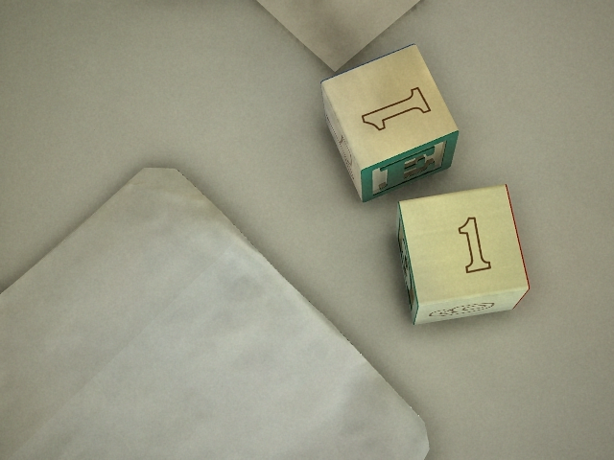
Would the lettered cube at (366, 101) be farther from the viewpoint than the spot at (142, 57)?
[A] No [B] Yes
=> A
Where along the depth axis is the spot at (279, 339), counting from the camera?
[A] 17 centimetres [B] 25 centimetres [C] 12 centimetres
=> B
What is the depth value of the spot at (461, 172)?
[A] 14 centimetres [B] 27 centimetres
=> B
How far is the spot at (186, 425) away from the lettered cube at (366, 101)?
[A] 6 centimetres [B] 11 centimetres
=> B
Could you estimate how far the spot at (186, 425) is from the camera?
[A] 45 centimetres [B] 25 centimetres
=> B
Please report the distance between the lens and the spot at (112, 356).
[A] 26 centimetres [B] 44 centimetres [C] 15 centimetres [D] 75 centimetres
=> A
Please verify whether the lens is less than 10 centimetres from the spot at (448, 118).
[A] Yes [B] No
=> B
